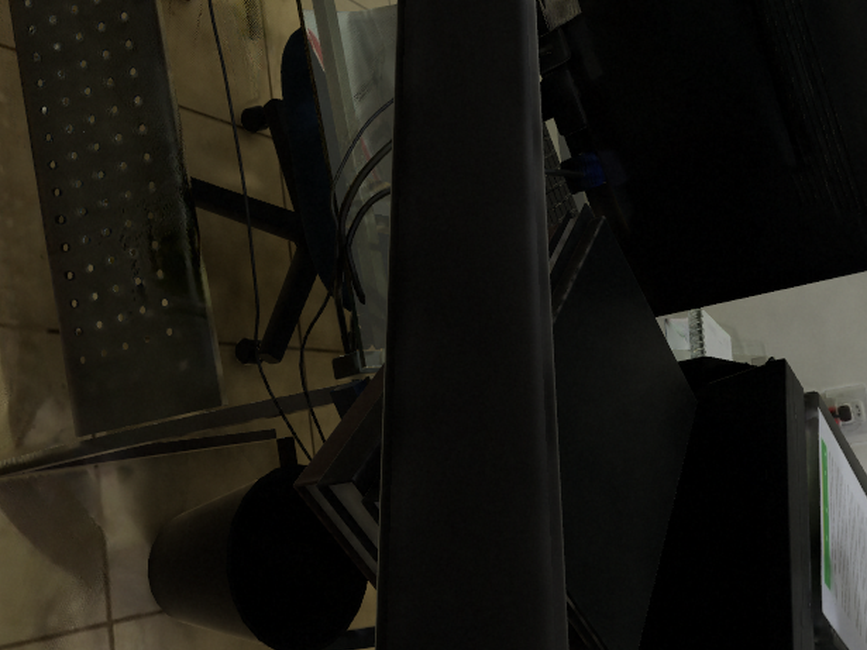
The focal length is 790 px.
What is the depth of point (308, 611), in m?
1.293
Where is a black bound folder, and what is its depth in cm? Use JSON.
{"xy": [475, 120], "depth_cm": 8.2}
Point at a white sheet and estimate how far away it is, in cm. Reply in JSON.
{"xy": [852, 532], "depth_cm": 78.4}
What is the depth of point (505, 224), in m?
0.077
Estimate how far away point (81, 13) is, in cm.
102.4
